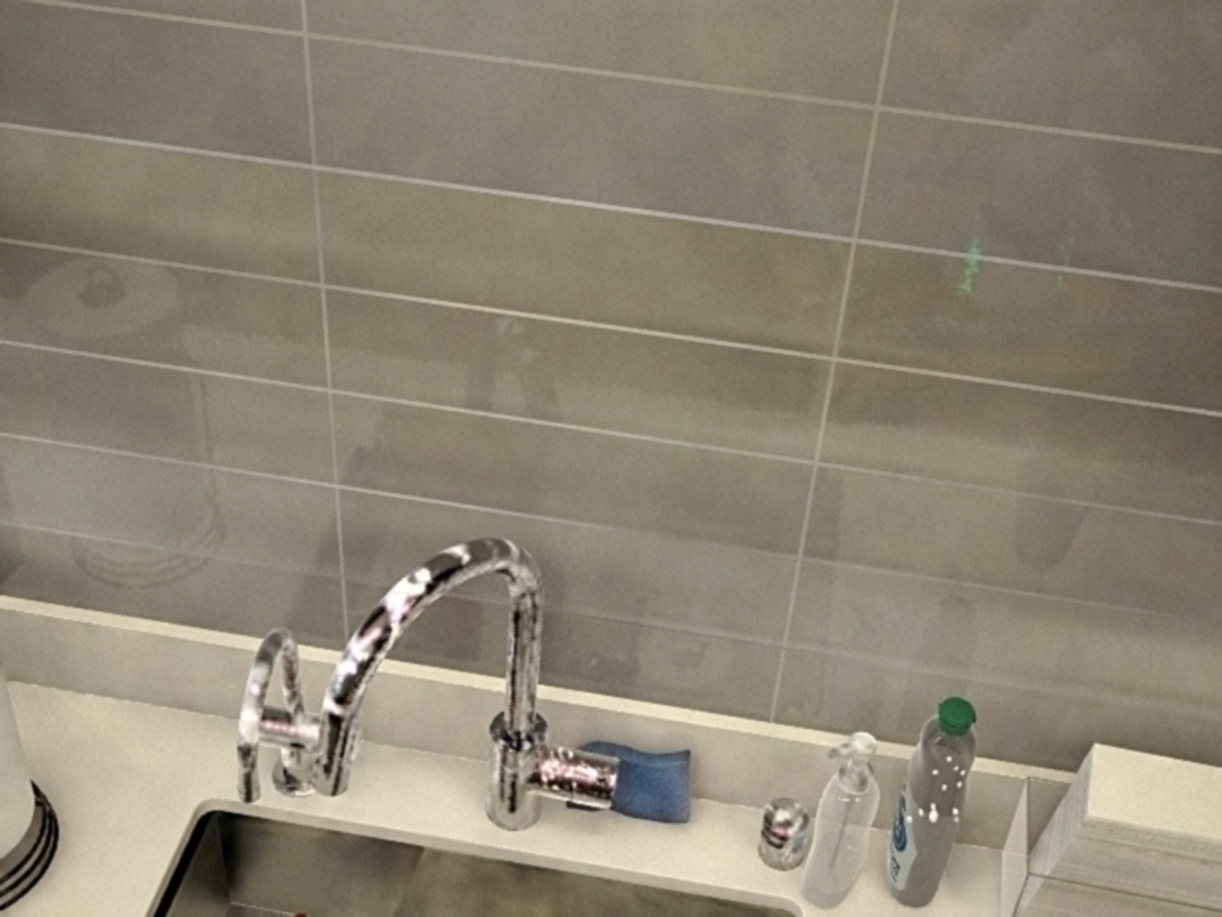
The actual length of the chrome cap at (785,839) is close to 7 centimeters.
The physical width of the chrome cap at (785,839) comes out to 4 centimeters.
